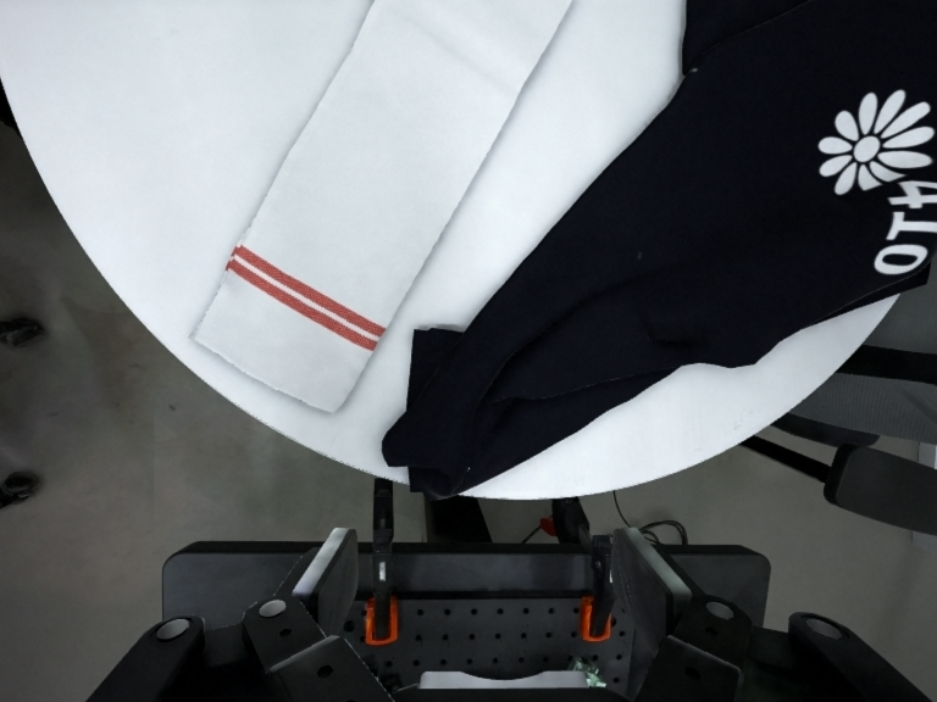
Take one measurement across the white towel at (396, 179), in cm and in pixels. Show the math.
True span ≈ 14.0 cm
Edges: (305, 128), (453, 211)
Apparent span = √((453 − 305)² + (211 − 128)²) = 170 px
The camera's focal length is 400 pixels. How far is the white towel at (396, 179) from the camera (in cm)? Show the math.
Distance = focal length × true span ÷ apparent span = 400 × 14.0 ÷ 170 = 32.9 cm
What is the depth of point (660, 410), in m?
0.407
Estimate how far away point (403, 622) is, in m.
0.375
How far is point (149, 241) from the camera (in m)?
0.335
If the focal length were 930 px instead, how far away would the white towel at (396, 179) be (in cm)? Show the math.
Distance = focal length × true span ÷ apparent span = 930 × 14.0 ÷ 170 = 76.6 cm
